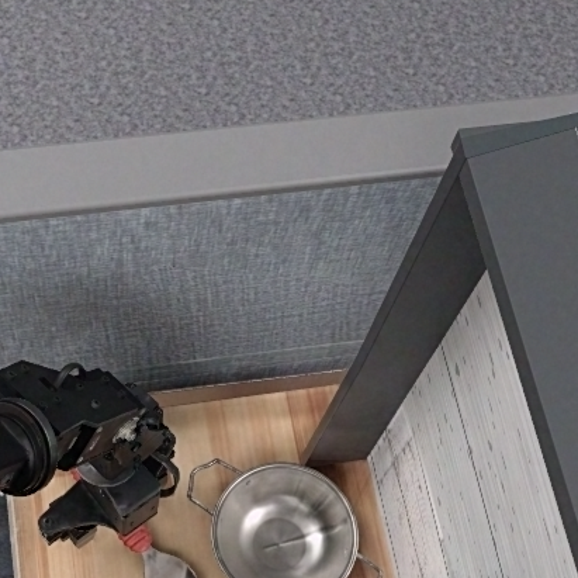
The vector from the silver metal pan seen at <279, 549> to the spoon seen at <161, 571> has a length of 83 mm.
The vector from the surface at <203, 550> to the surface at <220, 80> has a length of 1049 mm.
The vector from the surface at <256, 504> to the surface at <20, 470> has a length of 286 mm.
